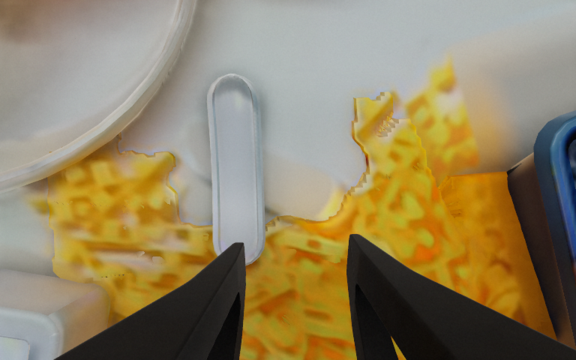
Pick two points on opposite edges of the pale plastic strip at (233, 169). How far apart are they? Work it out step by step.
True span ≈ 2.0 cm
Endpoints: (211, 171), (263, 168)
Span in pixels = sqrt((263 - 211)^2 + (171 - 168)^2) = 52 px
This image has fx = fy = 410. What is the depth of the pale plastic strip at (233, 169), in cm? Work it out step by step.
Distance = focal length * true span / span in pixels = 410 * 2.0 / 52 = 15.8 cm
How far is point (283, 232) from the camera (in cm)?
16.2
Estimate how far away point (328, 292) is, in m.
0.16
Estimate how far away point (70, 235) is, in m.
0.16
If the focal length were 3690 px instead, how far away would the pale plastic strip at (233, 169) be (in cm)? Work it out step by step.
Distance = focal length * true span / span in pixels = 3690 * 2.0 / 52 = 141.9 cm
